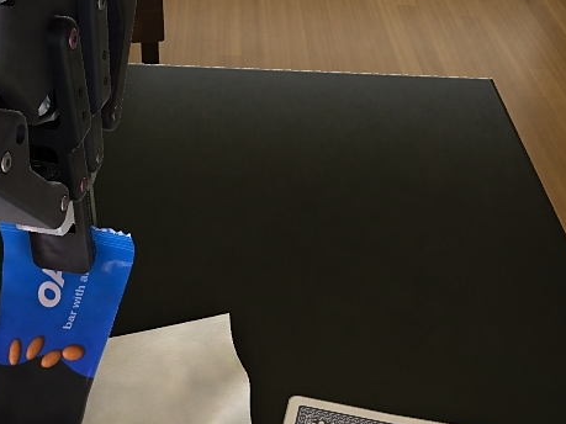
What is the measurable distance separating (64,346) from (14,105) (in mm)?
103

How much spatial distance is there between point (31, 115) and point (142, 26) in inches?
24.59

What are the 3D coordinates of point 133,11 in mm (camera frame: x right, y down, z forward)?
(-54, -73, 306)

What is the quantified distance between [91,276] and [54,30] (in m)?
0.109

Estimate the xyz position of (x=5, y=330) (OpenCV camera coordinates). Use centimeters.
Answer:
(-10.1, 4.3, 30.6)

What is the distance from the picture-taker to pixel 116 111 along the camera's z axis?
11.89 inches

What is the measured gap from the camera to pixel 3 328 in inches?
12.07

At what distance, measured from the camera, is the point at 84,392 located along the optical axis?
0.979 feet

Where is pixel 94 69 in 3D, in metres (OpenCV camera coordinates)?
(-0.060, -0.045, 0.266)

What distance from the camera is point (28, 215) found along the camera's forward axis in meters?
0.241

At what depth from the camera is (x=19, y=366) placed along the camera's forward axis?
30.2 cm

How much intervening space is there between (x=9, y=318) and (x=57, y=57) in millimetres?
114

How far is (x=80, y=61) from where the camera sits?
249 millimetres

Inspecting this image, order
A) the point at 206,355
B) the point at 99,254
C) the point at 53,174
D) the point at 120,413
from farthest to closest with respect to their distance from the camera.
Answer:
the point at 206,355
the point at 120,413
the point at 99,254
the point at 53,174

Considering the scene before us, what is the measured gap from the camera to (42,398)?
297 millimetres

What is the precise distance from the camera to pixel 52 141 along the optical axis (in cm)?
26.1

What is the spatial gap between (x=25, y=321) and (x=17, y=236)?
0.104 feet

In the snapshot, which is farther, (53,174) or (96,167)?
(96,167)

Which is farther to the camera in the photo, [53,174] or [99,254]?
[99,254]

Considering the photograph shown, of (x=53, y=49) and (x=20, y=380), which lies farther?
(x=20, y=380)

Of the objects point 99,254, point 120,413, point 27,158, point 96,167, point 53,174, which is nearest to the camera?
point 27,158

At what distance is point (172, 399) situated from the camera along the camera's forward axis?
13.76 inches

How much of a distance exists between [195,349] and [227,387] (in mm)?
36
